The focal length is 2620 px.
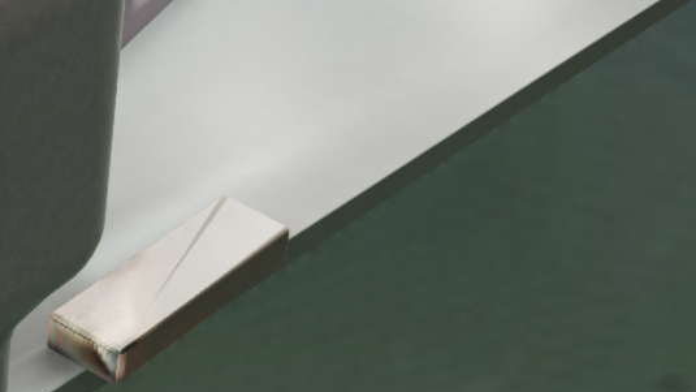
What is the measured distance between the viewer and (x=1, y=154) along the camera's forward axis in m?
1.177

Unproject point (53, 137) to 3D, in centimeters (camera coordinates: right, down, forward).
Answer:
(-13.5, -2.7, 120.5)

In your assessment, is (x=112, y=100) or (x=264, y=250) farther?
(x=264, y=250)

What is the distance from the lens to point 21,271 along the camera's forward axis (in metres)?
1.233

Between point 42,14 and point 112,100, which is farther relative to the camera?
point 112,100

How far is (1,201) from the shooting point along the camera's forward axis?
119.3 cm

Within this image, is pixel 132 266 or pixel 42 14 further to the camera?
pixel 132 266

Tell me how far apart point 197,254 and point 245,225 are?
0.052m

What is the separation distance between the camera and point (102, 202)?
1269 mm

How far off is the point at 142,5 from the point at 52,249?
2.860 ft

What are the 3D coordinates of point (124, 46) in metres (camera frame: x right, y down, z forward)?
(-0.178, -0.119, 2.091)

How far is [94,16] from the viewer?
1188 mm

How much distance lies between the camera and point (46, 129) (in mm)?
1197

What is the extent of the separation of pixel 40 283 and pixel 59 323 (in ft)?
1.648

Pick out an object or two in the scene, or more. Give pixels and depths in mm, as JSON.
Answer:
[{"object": "beige rectangular block", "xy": [238, 233], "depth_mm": 1859}]

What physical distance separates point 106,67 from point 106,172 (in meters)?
0.067

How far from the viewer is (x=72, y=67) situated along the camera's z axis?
119.2cm

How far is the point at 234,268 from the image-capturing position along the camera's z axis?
1825 mm
